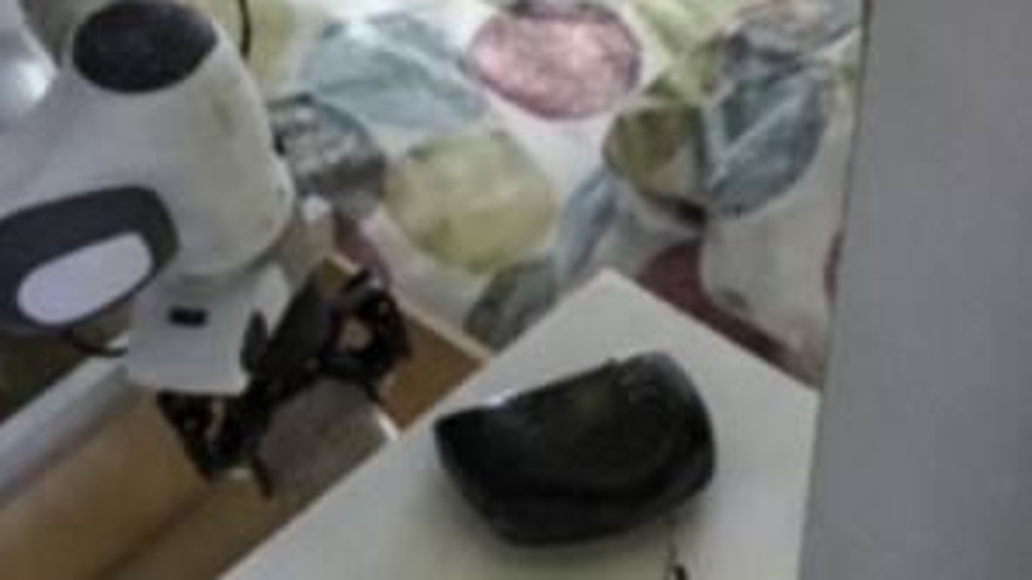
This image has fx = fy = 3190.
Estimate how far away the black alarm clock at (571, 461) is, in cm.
165.0
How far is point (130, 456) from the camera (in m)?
1.83
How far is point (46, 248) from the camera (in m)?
1.55
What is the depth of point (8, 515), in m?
1.77
